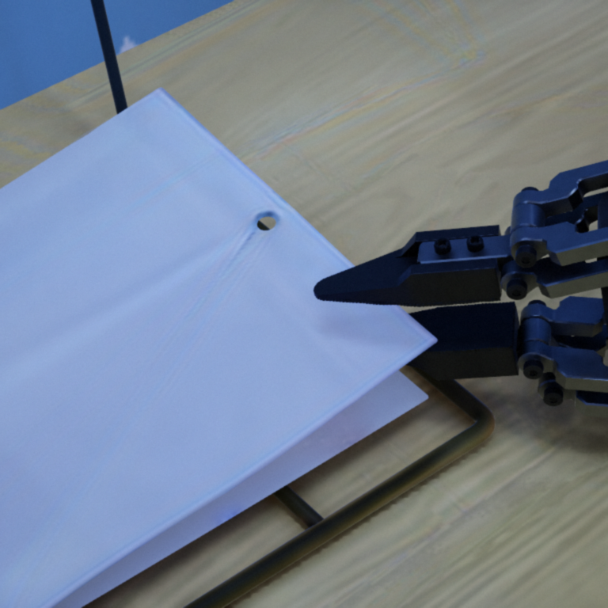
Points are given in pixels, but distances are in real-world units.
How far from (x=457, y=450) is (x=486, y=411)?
1.9 cm

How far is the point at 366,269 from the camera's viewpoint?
508 mm

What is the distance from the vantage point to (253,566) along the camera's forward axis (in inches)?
19.25

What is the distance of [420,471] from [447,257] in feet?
0.232

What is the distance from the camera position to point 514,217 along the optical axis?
0.482 m

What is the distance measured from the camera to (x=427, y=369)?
517 millimetres

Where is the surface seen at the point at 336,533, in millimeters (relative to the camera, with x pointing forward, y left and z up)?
(500, -10, -70)

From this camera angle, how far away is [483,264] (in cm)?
48.5

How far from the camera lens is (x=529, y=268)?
0.482 meters

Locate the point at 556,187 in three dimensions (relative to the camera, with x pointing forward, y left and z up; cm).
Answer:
(48.6, -7.5, 3.5)

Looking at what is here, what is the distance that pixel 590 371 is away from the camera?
0.499 meters

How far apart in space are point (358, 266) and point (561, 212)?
6.7 cm

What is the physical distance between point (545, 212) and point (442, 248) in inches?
1.28

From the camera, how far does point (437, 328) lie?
51.8 cm

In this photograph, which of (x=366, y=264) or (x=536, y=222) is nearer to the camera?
(x=536, y=222)
